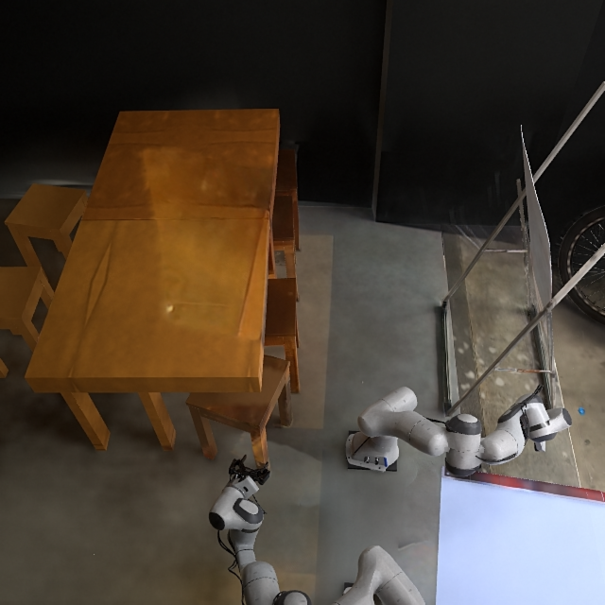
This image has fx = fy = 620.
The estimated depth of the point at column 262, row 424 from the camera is two hundred twenty-six centimetres.
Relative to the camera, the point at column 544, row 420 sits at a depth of two hundred thirty centimetres.
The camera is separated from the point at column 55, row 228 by two hundred ninety centimetres.
